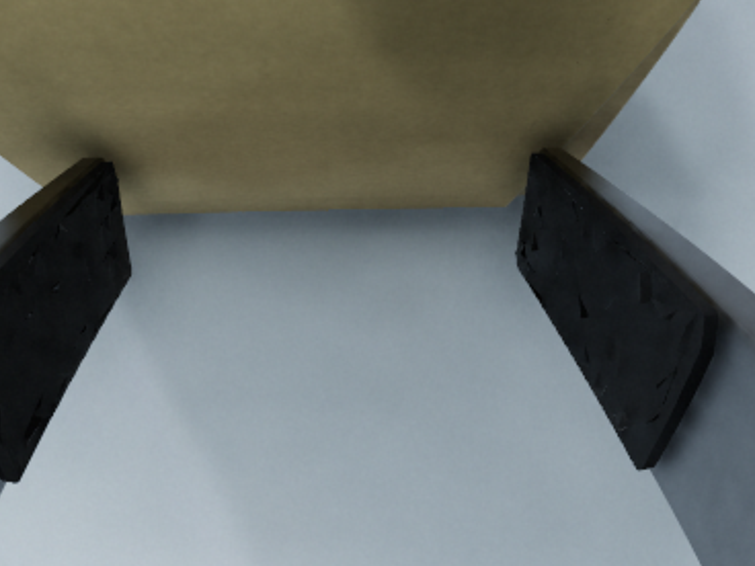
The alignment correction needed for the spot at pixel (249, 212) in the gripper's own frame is 17 mm to the left and 11 mm down.
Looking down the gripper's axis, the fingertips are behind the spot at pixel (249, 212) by 27 mm.
